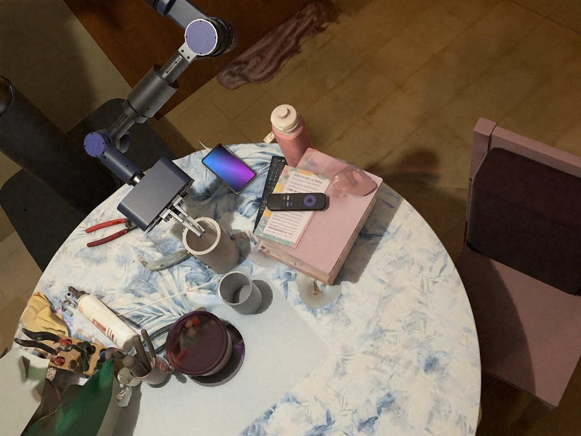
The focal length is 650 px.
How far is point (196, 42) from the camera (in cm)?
136.9
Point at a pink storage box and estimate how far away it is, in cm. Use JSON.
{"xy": [345, 212], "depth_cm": 148.0}
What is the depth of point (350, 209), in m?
1.481
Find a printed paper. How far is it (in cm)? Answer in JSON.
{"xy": [295, 227], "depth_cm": 149.0}
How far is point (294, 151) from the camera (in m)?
1.555
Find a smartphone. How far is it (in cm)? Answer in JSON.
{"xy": [240, 179], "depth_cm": 170.4}
